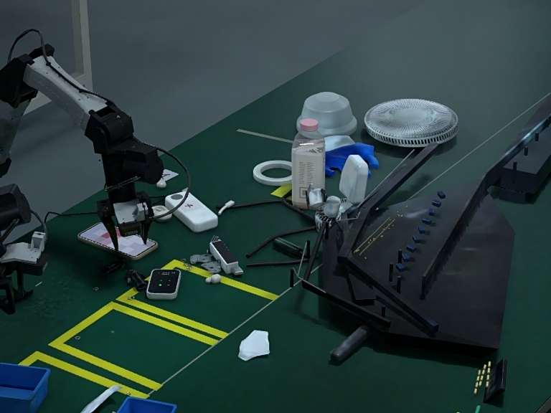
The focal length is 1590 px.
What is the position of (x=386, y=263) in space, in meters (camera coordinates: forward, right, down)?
(3.210, 0.224, 0.115)

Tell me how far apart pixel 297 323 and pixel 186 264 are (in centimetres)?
32.6

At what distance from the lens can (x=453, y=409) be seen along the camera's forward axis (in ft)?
9.330

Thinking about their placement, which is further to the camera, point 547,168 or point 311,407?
point 547,168

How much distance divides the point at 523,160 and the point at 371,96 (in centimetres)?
63.4

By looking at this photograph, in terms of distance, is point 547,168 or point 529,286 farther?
point 547,168

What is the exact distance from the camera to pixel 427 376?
293.6cm

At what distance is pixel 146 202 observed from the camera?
10.433 ft

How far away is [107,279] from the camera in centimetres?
325.7

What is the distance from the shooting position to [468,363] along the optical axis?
2975mm

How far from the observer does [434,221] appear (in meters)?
3.371

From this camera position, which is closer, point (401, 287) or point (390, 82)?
point (401, 287)

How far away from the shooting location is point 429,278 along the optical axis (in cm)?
308.9

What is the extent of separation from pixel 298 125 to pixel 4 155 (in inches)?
31.69

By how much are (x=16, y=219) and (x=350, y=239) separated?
2.432 ft

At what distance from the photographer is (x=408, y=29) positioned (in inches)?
176.42

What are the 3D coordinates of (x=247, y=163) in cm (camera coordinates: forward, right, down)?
(373.3, -6.5, -10.2)
